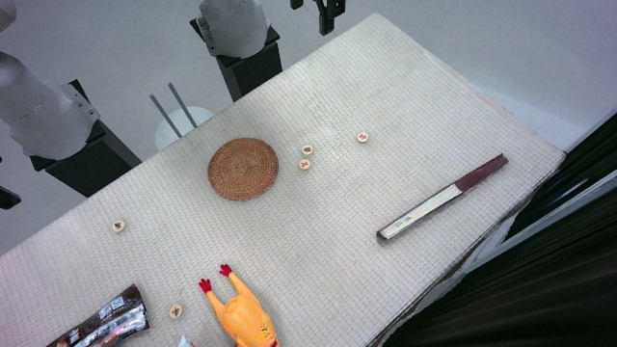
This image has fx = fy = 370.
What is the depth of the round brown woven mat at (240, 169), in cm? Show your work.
Actual span ≈ 15.9 cm
Opposite edges: (207, 169), (278, 169)
Span in the image = 278 − 207 = 71 px
Distance = focal length × actual span / span in the image = 370 × 15.9 / 71 = 82.9 cm
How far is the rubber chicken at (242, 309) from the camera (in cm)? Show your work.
Actual span ≈ 8.1 cm
Opposite edges: (220, 324), (258, 300)
Span in the image = √((258 − 220)² + (324 − 300)²) = 45 px
Distance = focal length × actual span / span in the image = 370 × 8.1 / 45 = 66.6 cm
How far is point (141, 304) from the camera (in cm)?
68.7
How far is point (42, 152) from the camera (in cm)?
84.0
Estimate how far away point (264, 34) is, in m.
0.970
